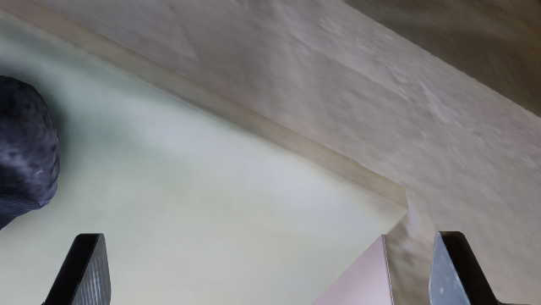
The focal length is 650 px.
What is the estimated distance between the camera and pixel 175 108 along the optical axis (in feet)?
0.801

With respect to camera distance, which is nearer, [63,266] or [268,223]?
[63,266]

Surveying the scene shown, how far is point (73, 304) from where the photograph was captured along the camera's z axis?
14.1 centimetres

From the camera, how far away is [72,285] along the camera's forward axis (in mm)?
146

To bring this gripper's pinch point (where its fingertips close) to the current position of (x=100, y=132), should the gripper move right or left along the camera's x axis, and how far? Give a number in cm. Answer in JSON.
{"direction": "left", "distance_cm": 6.6}

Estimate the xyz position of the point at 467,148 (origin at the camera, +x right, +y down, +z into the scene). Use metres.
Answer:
(0.119, -0.002, 0.394)

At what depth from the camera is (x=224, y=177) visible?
264 mm

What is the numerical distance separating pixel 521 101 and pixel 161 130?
1.178ft

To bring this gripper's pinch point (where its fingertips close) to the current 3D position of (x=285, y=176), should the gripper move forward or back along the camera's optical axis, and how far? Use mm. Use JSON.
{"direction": "forward", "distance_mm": 79}

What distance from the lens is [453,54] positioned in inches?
19.93

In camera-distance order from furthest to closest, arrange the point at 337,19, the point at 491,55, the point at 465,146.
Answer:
the point at 491,55
the point at 337,19
the point at 465,146

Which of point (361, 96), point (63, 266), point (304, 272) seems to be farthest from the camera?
point (361, 96)

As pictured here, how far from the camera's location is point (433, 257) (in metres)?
0.171

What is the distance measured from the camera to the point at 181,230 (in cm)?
28.3

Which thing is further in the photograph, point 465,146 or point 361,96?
point 465,146

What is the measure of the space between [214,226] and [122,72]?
0.268 ft

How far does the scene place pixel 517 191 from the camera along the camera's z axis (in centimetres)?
38.8

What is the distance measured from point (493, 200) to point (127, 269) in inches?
7.95

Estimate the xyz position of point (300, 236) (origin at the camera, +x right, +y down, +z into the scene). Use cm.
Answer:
(1.3, 3.7, 28.4)

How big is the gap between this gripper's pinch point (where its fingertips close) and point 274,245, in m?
0.105

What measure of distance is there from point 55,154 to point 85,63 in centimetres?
3.5

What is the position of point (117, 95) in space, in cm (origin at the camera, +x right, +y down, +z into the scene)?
(-5.7, -2.1, 24.1)

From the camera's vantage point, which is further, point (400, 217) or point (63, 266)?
point (400, 217)

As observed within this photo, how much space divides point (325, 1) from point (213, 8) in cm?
11.9

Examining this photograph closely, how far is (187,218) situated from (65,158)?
56mm

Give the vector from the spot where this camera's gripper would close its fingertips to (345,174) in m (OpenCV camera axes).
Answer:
(0.031, -0.014, 0.082)

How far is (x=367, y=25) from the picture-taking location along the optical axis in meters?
0.449
